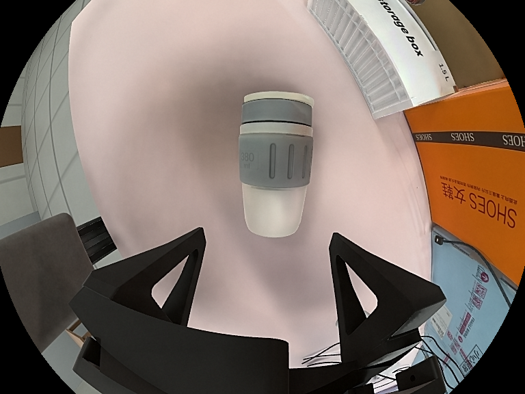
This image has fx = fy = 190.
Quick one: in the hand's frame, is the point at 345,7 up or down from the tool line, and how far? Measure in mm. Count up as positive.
212
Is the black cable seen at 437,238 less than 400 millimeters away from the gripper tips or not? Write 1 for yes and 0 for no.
1
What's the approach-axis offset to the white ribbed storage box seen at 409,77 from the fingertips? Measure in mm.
78
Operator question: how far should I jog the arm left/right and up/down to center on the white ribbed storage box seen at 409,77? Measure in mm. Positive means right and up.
138, 127
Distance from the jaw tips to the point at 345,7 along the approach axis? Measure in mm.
121
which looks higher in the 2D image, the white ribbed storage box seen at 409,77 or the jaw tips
the white ribbed storage box seen at 409,77
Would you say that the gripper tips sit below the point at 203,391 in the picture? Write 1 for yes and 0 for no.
0
